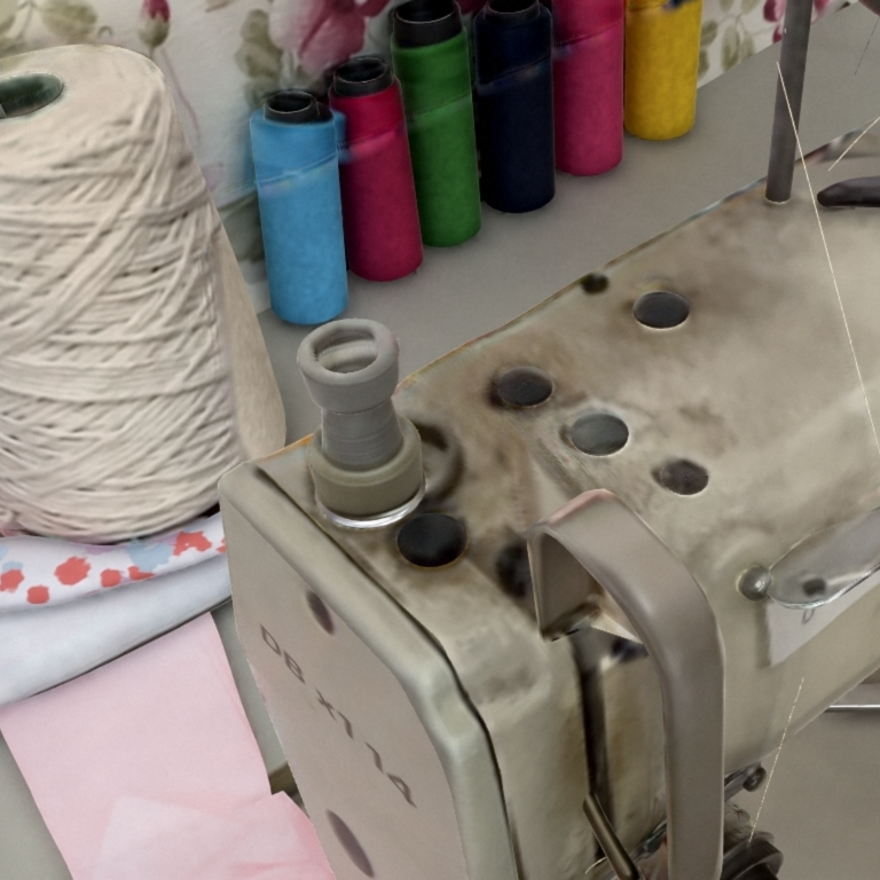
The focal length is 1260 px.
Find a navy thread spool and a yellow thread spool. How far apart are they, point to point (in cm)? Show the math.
Navy thread spool: at (528, 152), depth ≈ 64.0 cm
Yellow thread spool: at (646, 91), depth ≈ 68.1 cm
Offset in the image plane ≈ 8.2 cm
Depth offset = 68.1 − 64.0 = 4.1 cm
Total distance = √(offset in the image plane² + depth offset²) = √(8.2² + 4.1²) = 9.2 cm
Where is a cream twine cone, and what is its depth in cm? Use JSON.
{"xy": [89, 374], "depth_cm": 44.8}
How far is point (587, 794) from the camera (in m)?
0.215
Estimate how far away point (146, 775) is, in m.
0.437
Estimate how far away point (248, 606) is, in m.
0.249
